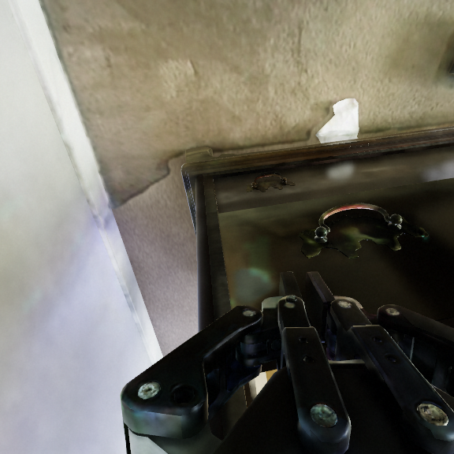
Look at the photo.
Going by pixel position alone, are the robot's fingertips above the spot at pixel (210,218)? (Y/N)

N

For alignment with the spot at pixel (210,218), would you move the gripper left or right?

left

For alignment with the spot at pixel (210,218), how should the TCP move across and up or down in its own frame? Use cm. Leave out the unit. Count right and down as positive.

[-8.9, 2.4]

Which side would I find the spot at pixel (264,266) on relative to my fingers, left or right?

left

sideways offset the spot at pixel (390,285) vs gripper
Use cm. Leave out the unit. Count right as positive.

6.0

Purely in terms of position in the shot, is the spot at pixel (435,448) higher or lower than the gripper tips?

lower

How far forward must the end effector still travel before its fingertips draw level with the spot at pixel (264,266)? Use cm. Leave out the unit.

3.4

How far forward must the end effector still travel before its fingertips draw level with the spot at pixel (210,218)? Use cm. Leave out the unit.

30.4

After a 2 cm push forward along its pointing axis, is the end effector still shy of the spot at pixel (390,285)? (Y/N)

N

